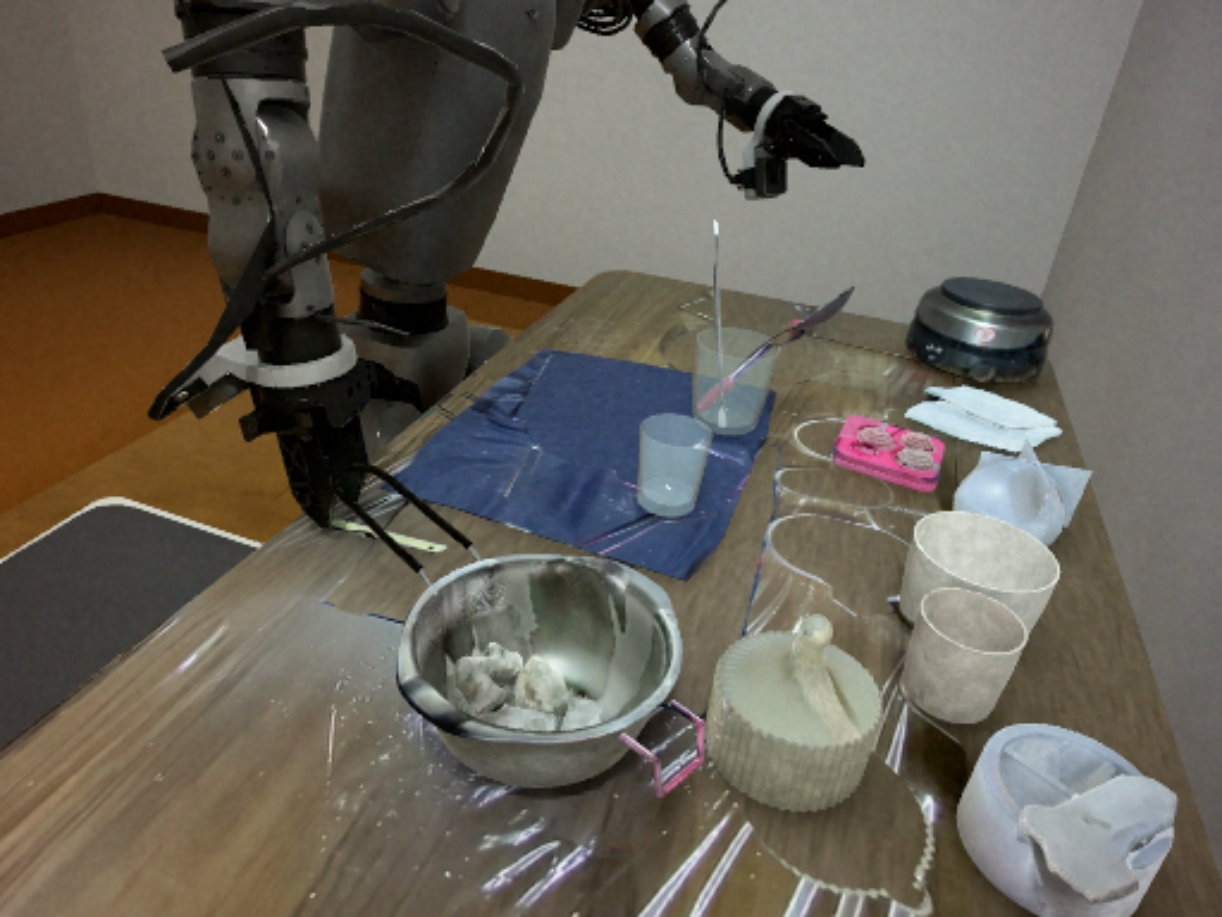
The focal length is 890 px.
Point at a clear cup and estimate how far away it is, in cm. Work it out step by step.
Position in the image: (679, 483)
Edge pixels: (656, 513), (680, 415)
Span in the image = √((680 - 656)² + (513 - 415)²) = 101 px
True span ≈ 7.5 cm
Distance from the camera = focal length · true span / span in the image = 890 · 7.5 / 101 = 66.1 cm
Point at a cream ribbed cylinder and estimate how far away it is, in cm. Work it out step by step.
Position in the image: (786, 710)
Edge pixels: (776, 807), (814, 613)
Span in the image = √((814 - 776)² + (807 - 613)²) = 198 px
True span ≈ 9.5 cm
Distance from the camera = focal length · true span / span in the image = 890 · 9.5 / 198 = 42.7 cm
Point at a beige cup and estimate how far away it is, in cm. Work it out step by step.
Position in the image: (965, 672)
Edge pixels: (932, 716), (985, 595)
Span in the image = √((985 - 932)² + (716 - 595)²) = 132 px
True span ≈ 7.5 cm
Distance from the camera = focal length · true span / span in the image = 890 · 7.5 / 132 = 50.6 cm
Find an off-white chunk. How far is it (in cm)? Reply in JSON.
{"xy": [497, 665], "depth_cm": 45.6}
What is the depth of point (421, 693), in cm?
38.4
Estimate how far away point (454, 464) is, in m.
0.678
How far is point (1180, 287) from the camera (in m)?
1.517
